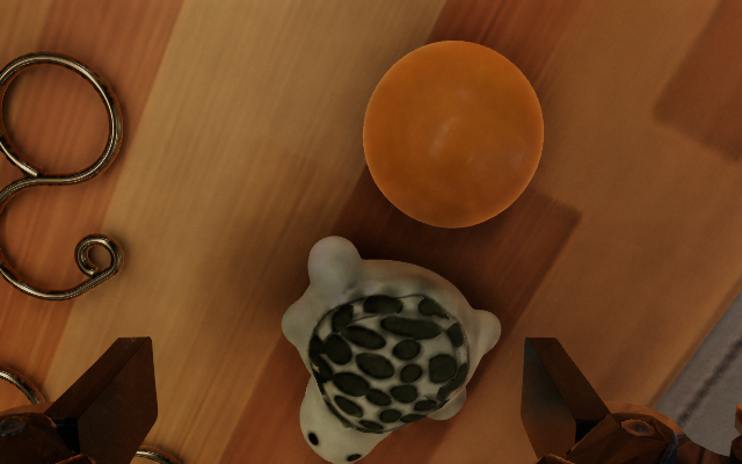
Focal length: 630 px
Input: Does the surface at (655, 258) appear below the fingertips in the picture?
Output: No.
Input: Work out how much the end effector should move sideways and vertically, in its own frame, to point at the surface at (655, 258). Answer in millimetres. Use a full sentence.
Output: It's 88 mm right and 18 mm up in the gripper's frame.
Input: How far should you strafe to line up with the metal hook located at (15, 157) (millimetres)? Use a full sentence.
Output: The TCP must translate sideways to align with the metal hook located at (15, 157), by 89 mm left.
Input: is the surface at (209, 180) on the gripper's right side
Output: no
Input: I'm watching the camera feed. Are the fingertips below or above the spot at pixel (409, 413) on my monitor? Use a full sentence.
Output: In the 2D image, the fingertips are above the spot at pixel (409, 413).
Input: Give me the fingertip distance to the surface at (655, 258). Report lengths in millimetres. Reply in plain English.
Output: Straight-line range from the fingertips to the surface at (655, 258): 93 mm.
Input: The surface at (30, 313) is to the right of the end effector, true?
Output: no
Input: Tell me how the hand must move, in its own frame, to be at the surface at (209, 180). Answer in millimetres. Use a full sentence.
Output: It's 37 mm left, 40 mm up and 25 mm forward in the gripper's frame.
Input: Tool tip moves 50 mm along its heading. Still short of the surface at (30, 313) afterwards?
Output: no
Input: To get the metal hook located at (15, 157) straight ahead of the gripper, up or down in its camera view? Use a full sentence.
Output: To face the metal hook located at (15, 157) head-on, the arm should shift in its camera frame up.
